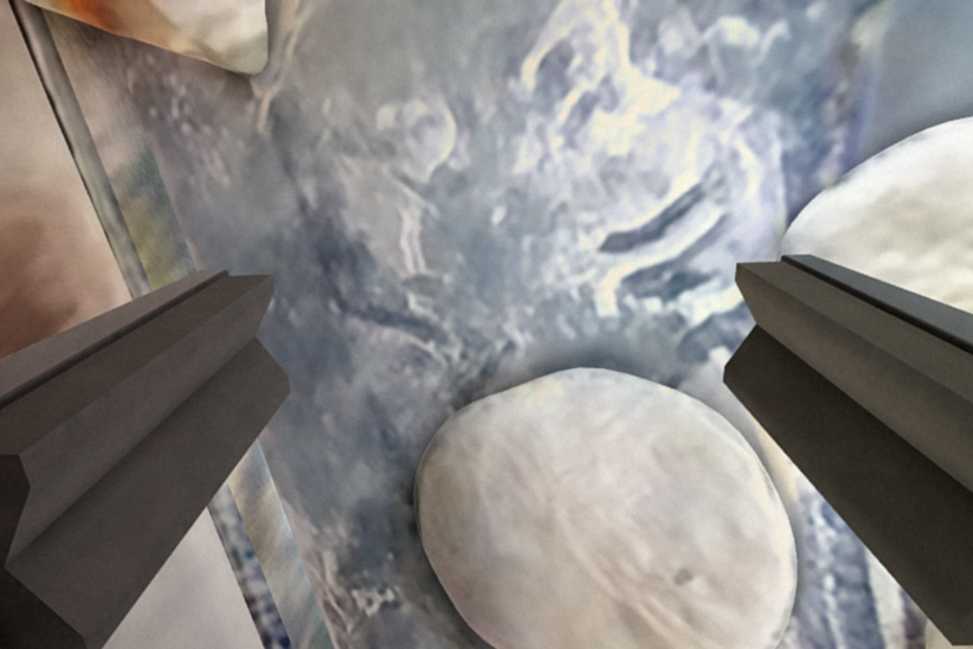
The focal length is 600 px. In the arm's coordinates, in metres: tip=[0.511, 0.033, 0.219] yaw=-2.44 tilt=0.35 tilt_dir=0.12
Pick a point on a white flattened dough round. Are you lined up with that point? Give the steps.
White flattened dough round: at (691, 579)
Where the gripper would land: (594, 271)
Error right in the picture ≈ 0.039 m
Error up in the picture ≈ -0.114 m
Picture right, in the arm's axes = (cos(yaw), sin(yaw)) = (cos(-2.44), sin(-2.44)) = (-0.764, -0.645)
Picture up, in the arm's axes = (-sin(yaw), cos(yaw)) = (0.645, -0.764)
Move = error right · picture right + error up · picture up = 0.039 · (-0.764, -0.645) + (-0.114) · (0.645, -0.764) = (-0.103, 0.062) m
New position = tip + move = (0.511, 0.033) + (-0.103, 0.062) = (0.408, 0.095) m
Distance to move = √((-0.103)² + 0.062²) = 0.120 m
Lined up (within 0.02 m)? 0.120 ≥ 0.02, so no
